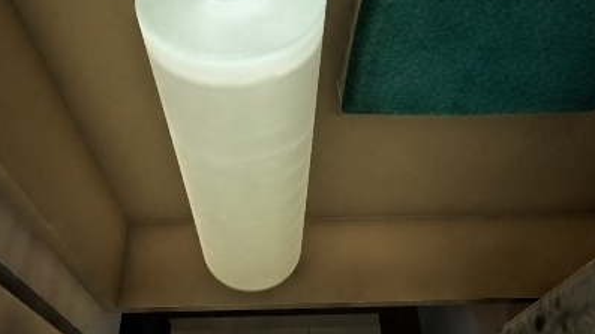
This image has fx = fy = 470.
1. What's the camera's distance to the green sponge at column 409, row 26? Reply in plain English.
Its depth is about 189 mm.
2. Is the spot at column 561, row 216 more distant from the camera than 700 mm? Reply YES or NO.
NO
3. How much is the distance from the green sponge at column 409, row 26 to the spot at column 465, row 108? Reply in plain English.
Around 56 mm, point to point.
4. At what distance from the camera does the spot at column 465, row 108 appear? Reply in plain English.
Around 224 mm.
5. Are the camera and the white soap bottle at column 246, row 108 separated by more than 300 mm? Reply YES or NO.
NO
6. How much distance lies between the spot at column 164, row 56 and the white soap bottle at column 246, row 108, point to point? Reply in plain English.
About 30 mm.
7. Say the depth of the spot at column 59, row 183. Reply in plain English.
About 218 mm from the camera.
